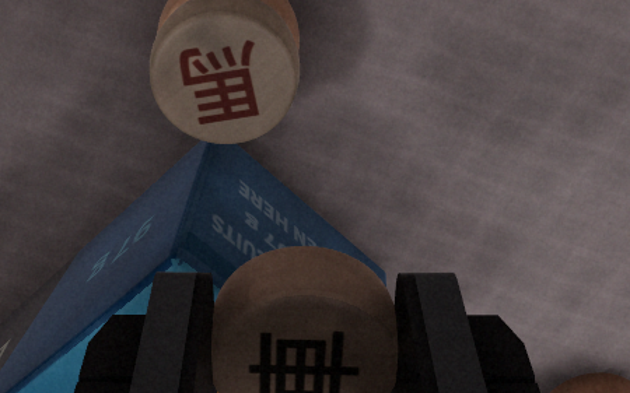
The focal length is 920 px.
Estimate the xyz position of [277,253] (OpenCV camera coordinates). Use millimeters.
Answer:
(-5, 7, 117)

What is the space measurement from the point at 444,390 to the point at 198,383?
0.086ft

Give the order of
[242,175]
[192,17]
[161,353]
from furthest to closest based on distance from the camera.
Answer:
1. [242,175]
2. [192,17]
3. [161,353]

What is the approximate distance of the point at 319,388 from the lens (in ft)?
0.389

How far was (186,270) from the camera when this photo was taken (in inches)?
5.52

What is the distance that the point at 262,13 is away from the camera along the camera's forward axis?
0.486ft

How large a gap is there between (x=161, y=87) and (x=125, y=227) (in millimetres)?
36

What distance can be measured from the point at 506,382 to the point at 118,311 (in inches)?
2.59

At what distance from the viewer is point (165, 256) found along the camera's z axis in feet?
0.464

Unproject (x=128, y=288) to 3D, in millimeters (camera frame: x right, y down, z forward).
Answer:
(-29, 15, 145)

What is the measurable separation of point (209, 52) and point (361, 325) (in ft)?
0.187

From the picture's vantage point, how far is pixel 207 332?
0.363 ft

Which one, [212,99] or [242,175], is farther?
[242,175]

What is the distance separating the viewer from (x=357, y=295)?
0.113m

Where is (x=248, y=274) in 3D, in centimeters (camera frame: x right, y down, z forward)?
(-0.8, 1.0, 11.6)

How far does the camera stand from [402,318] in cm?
11.2

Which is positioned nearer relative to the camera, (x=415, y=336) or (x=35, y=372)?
(x=415, y=336)

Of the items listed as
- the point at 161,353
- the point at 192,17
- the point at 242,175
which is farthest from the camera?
the point at 242,175

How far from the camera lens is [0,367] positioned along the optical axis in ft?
0.561

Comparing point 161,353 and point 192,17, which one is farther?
point 192,17

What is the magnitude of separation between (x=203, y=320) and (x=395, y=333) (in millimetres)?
25

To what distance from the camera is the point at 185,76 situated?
15.0 centimetres
